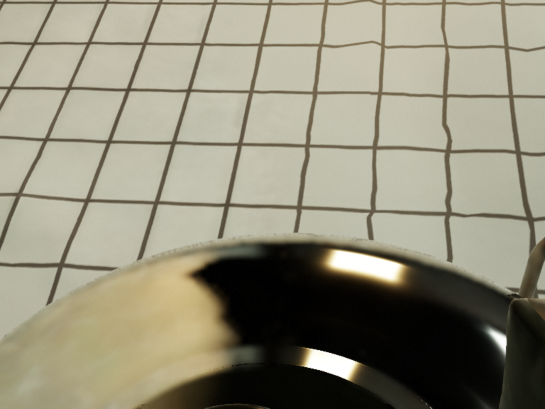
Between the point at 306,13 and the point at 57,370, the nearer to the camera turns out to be the point at 57,370.
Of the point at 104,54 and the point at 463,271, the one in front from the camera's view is the point at 463,271.
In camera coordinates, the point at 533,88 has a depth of 19.4in.
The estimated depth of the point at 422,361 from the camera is 7.1in.
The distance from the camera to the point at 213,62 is 21.0in.
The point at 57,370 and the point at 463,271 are 4.0in apart.
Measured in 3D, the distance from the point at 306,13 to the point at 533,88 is 6.4in.
